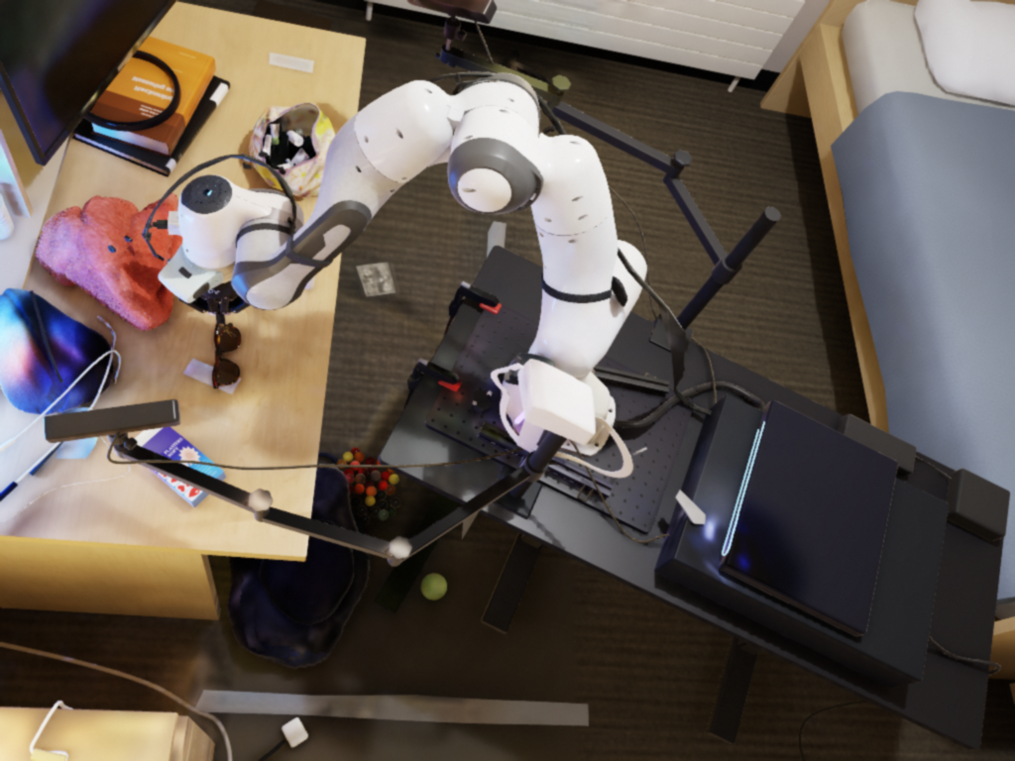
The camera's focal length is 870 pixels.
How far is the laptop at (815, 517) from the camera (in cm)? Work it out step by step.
Physical size ≈ 28.0 cm
Opposite edges: (738, 495), (884, 538)
Size in the image = √((884 - 738)² + (538 - 495)²) = 152 px
Distance = focal length × physical size / size in the image = 870 × 28.0 / 152 = 160.3 cm
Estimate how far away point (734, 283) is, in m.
2.937
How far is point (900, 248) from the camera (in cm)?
235.8
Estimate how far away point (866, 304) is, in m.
2.469
